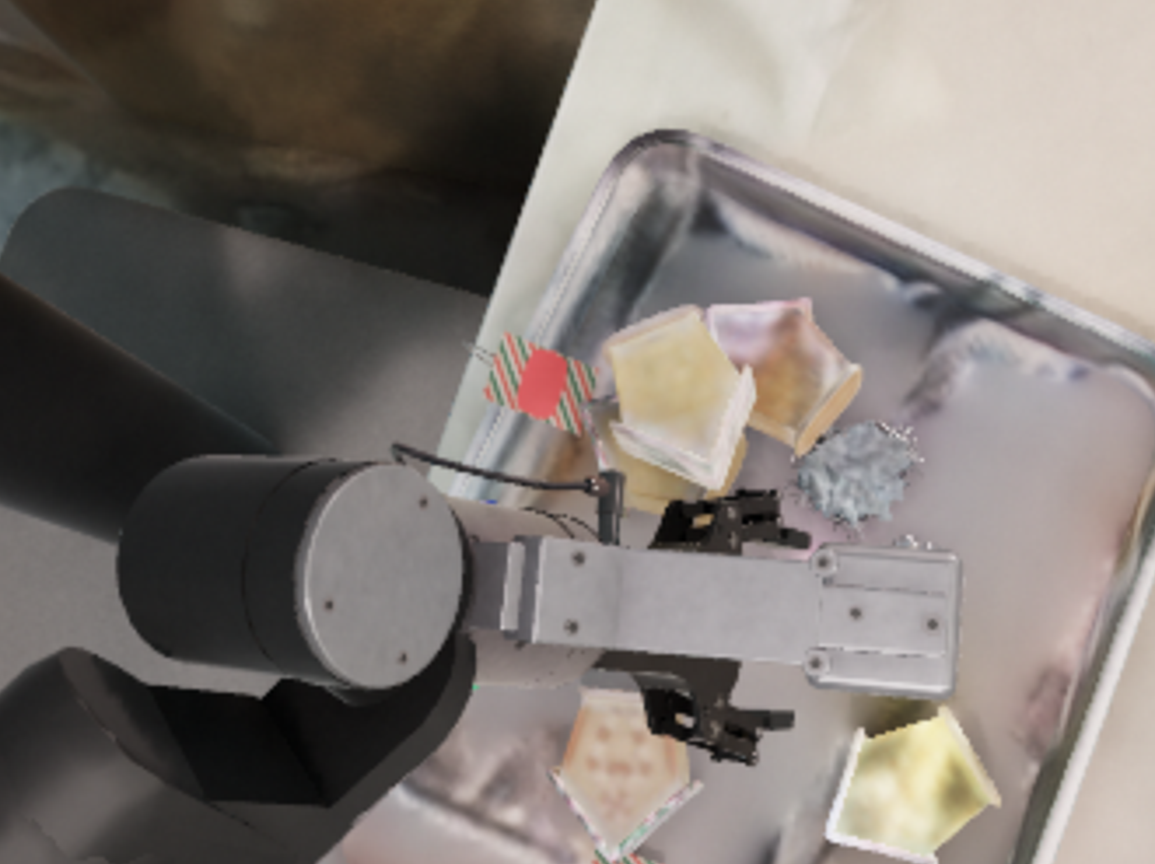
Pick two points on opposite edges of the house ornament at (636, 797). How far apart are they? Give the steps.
Actual size ≈ 5.7 cm
Endpoints: (581, 822), (689, 774)
Size in the image = √((689 - 581)² + (822 - 774)²) = 118 px
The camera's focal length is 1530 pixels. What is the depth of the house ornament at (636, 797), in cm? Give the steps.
Distance from the camera = focal length × actual size / size in the image = 1530 × 5.7 / 118 = 73.9 cm
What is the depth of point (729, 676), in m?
0.57
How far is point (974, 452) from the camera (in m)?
0.79
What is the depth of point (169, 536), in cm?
40.0
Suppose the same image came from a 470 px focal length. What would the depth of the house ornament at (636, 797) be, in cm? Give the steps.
Distance from the camera = focal length × actual size / size in the image = 470 × 5.7 / 118 = 22.7 cm
